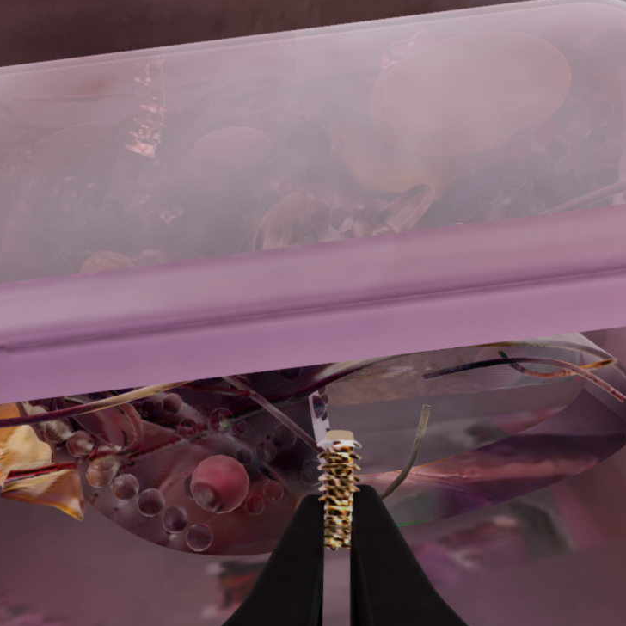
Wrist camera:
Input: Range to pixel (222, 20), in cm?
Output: 13.4cm
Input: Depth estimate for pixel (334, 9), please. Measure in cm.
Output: 13.4cm
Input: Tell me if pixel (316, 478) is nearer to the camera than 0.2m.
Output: yep
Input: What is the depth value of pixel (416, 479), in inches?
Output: 6.8in
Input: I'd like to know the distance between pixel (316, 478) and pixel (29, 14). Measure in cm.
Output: 9.8cm
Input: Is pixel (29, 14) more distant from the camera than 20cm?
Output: nope
